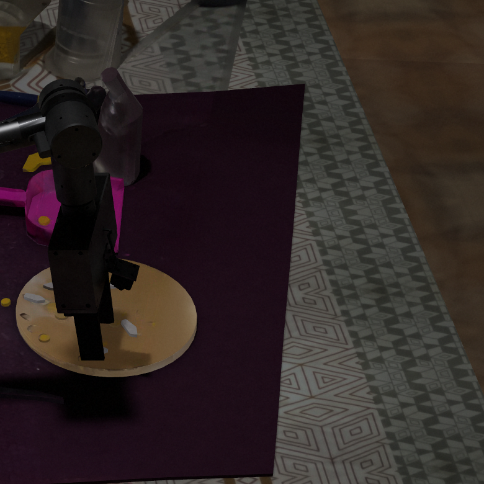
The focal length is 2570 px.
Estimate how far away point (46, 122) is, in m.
2.63
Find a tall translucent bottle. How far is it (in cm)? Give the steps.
Pixel: (80, 3)
Opposite edges: (58, 1), (123, 7)
Size in the image = √((123 − 58)² + (7 − 1)²) = 65 px
Physical size ≈ 8.6 cm
Distance = focal length × physical size / size in the image = 2570 × 8.6 / 65 = 340.0 cm
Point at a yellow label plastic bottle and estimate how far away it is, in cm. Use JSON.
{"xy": [0, 20], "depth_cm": 331.3}
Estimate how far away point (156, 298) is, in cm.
295.8
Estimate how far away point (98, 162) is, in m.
3.17
